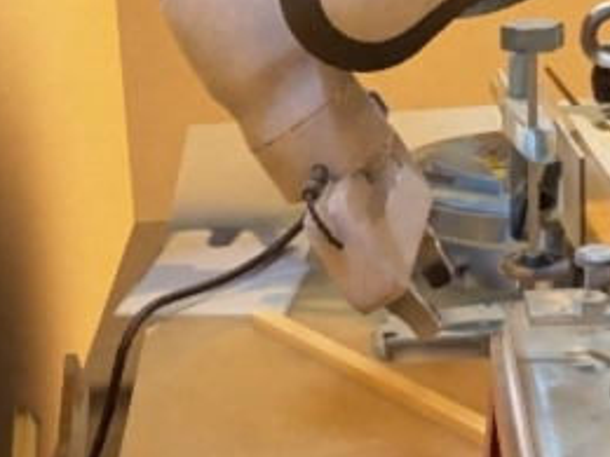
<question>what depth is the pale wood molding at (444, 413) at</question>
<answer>About 1.023 m.</answer>
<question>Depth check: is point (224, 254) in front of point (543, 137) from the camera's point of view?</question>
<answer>No.</answer>
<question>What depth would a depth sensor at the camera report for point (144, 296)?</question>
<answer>About 1.311 m.</answer>
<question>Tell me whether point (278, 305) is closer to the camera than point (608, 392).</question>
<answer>No.</answer>
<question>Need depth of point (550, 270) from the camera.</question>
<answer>About 1.039 m.</answer>
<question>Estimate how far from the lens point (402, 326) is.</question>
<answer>About 1.163 m.</answer>
